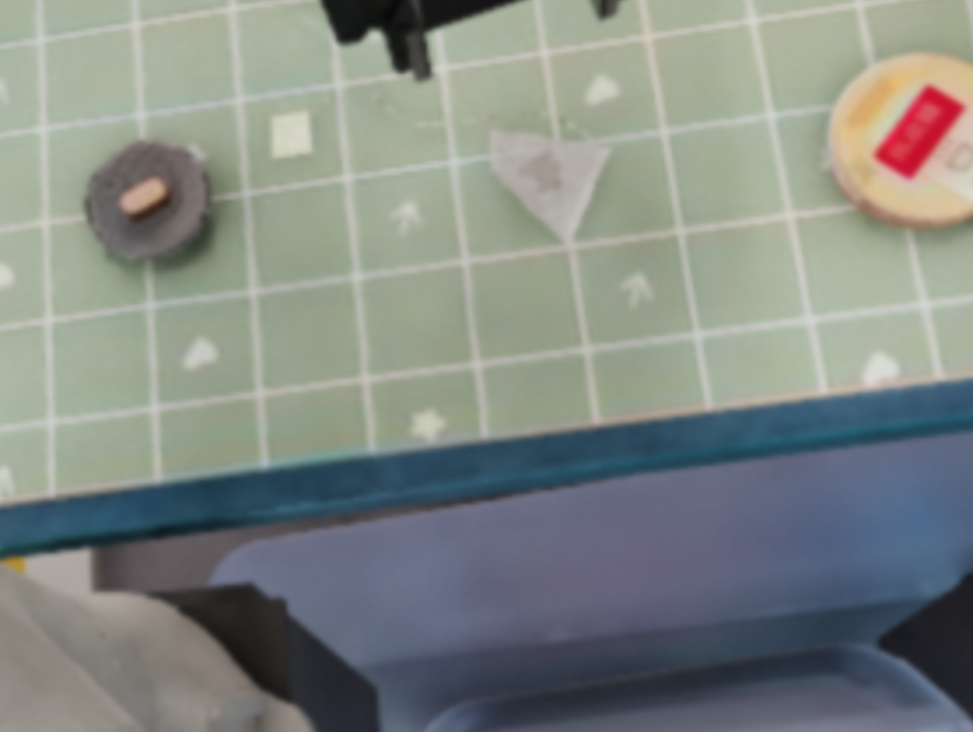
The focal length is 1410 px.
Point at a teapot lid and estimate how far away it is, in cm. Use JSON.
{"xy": [162, 176], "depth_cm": 65.8}
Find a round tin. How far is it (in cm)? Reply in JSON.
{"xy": [904, 113], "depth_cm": 62.0}
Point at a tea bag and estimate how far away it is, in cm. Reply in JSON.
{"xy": [554, 194], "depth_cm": 63.6}
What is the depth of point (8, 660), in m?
0.254
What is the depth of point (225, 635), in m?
0.607
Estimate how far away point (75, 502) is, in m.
0.641
